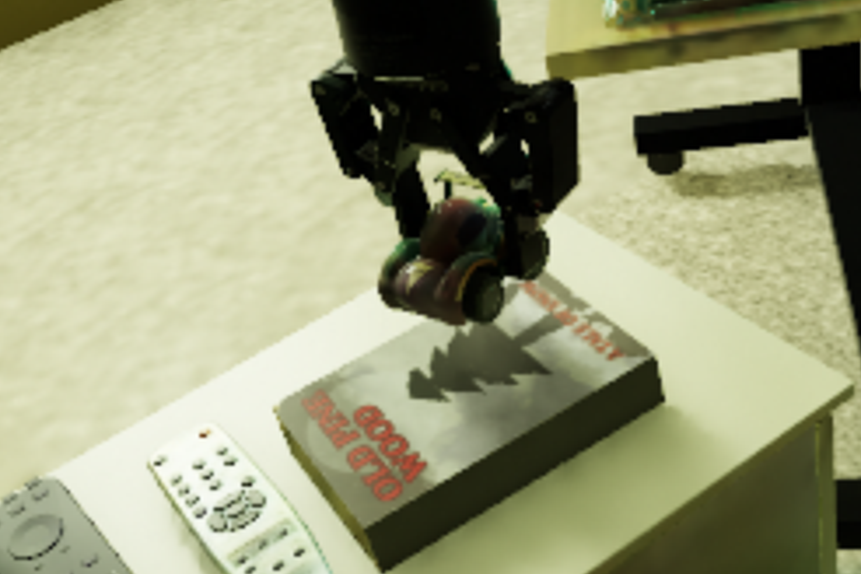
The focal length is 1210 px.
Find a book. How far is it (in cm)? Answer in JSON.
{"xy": [491, 404], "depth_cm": 59.8}
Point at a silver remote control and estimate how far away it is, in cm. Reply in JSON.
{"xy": [236, 530], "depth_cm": 58.0}
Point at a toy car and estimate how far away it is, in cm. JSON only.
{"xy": [449, 246], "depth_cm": 59.7}
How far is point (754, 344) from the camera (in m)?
0.632
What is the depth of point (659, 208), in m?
2.014
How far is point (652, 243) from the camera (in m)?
1.942
